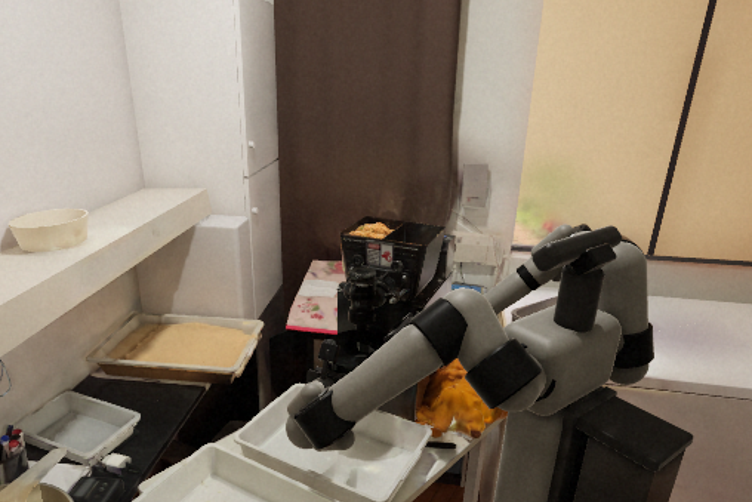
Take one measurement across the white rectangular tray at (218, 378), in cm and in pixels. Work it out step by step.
Physical size ≈ 52.7 cm
Edges: (103, 341), (252, 353)
Size in pixels = sqrt((252 - 103)^2 + (353 - 341)^2) = 149 px
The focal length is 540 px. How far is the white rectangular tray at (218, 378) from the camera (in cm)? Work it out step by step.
Distance from the camera = focal length * physical size / size in pixels = 540 * 52.7 / 149 = 191.0 cm
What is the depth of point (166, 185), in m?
2.072
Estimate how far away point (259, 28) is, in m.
2.015
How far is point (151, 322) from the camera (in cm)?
205.8
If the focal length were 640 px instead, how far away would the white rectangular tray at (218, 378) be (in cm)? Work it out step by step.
Distance from the camera = focal length * physical size / size in pixels = 640 * 52.7 / 149 = 226.4 cm
